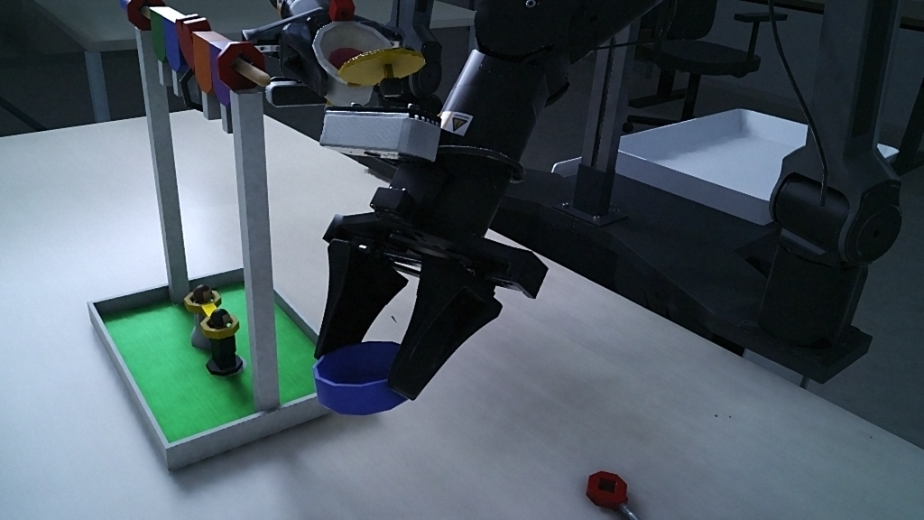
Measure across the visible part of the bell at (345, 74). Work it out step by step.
True size ~ 8.0 cm
Edge pixels: (326, 99), (378, 31)
Size in the image = sqrt((378 - 326)**2 + (99 - 31)**2) = 86 px
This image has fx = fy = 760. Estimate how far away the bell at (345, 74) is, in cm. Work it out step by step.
Distance = focal length * true size / size in the image = 760 * 8.0 / 86 = 70.7 cm
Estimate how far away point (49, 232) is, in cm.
87.5
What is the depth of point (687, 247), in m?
0.880
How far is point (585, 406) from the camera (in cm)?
64.7
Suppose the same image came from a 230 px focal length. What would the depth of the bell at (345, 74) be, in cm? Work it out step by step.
Distance = focal length * true size / size in the image = 230 * 8.0 / 86 = 21.4 cm
